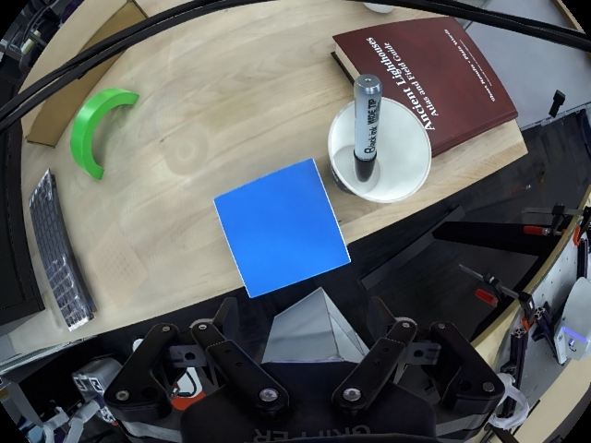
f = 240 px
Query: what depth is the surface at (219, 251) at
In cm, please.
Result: 28.7 cm
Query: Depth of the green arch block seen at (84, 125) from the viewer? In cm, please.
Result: 21.7 cm
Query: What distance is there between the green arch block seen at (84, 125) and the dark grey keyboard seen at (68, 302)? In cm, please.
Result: 31.6 cm
